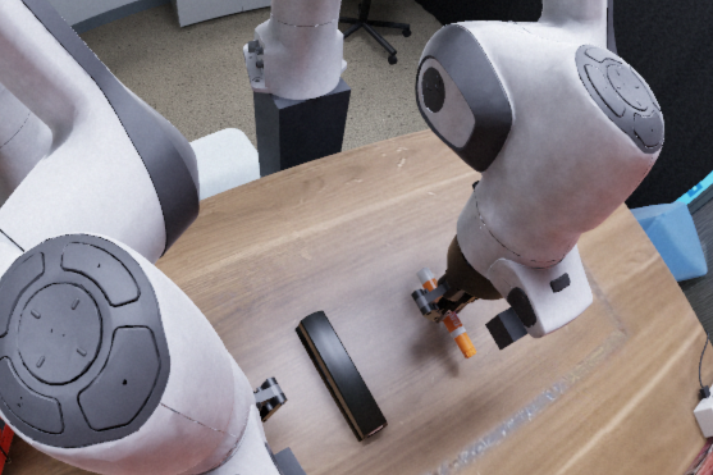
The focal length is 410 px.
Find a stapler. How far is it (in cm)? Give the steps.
Position in the image: (314, 329)
Opposite edges: (305, 316), (373, 433)
Apparent span = √((373 - 305)² + (433 - 316)²) = 135 px
Physical span ≈ 14.6 cm
Distance from the camera = focal length × physical span / apparent span = 410 × 14.6 / 135 = 44.3 cm
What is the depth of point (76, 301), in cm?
9.5
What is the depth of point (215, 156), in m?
1.114
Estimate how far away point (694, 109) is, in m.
1.264
